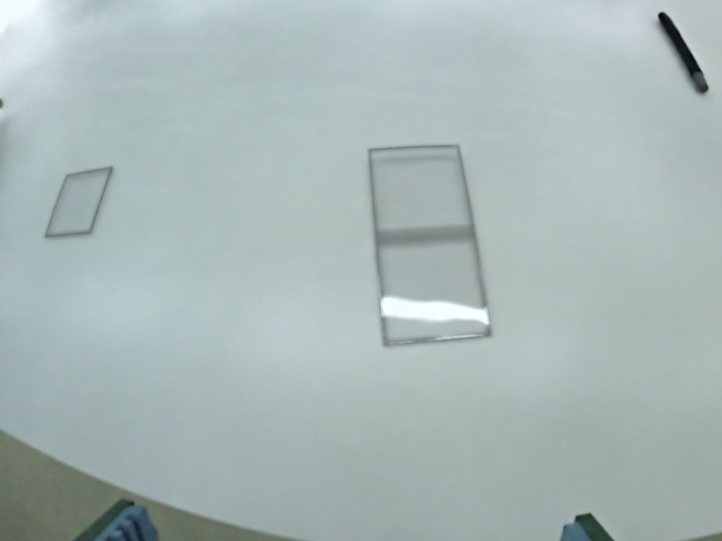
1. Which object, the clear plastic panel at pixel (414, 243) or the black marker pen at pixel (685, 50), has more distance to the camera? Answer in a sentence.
Comparing the black marker pen at pixel (685, 50) and the clear plastic panel at pixel (414, 243), the more distant object is the black marker pen.
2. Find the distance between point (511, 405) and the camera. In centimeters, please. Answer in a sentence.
The camera is separated from point (511, 405) by 16.6 centimeters.
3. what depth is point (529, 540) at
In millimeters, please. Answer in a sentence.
Looking through the camera, point (529, 540) is about 141 millimeters away.
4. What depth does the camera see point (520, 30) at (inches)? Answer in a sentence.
Point (520, 30) appears at a camera distance of 10.7 inches.
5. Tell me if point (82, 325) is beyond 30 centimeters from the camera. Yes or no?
no
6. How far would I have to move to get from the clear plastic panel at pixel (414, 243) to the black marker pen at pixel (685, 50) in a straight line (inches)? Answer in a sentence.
The clear plastic panel at pixel (414, 243) and the black marker pen at pixel (685, 50) sit about 13.5 inches from each other.
